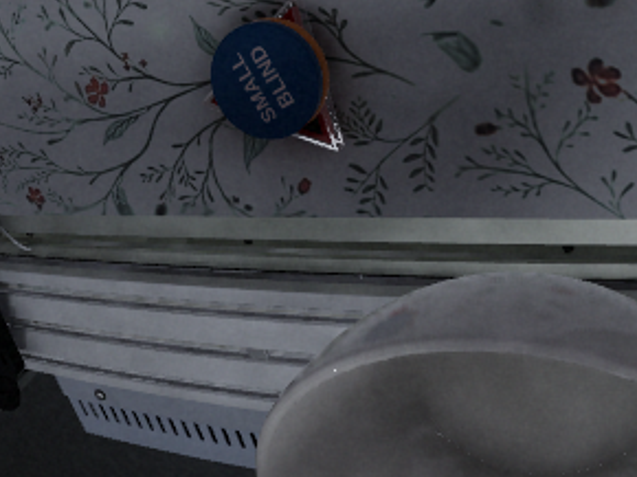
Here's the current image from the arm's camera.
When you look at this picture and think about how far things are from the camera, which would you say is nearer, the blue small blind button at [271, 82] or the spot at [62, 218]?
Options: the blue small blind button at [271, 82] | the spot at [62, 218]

the blue small blind button at [271, 82]

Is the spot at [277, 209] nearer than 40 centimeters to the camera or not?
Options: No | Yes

Yes

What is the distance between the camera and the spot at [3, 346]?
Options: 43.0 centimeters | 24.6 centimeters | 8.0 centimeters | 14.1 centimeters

43.0 centimeters

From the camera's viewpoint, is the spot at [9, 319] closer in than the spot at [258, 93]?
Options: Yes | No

No

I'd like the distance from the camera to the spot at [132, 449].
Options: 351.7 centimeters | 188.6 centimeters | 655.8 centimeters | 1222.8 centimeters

188.6 centimeters

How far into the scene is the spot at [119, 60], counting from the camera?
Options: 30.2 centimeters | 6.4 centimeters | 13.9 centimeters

30.2 centimeters

